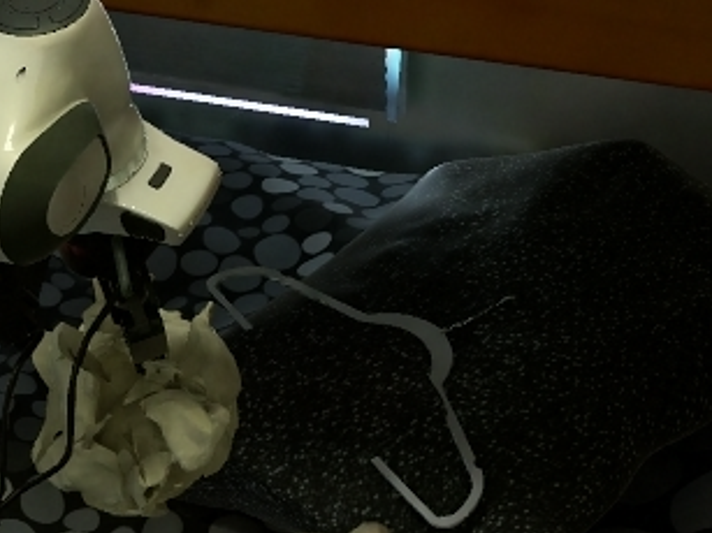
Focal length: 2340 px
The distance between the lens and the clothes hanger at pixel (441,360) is 7 feet.
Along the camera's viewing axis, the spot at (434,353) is 7 feet out.
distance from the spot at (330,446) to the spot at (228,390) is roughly 1 foot
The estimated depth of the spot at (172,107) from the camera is 10 feet.
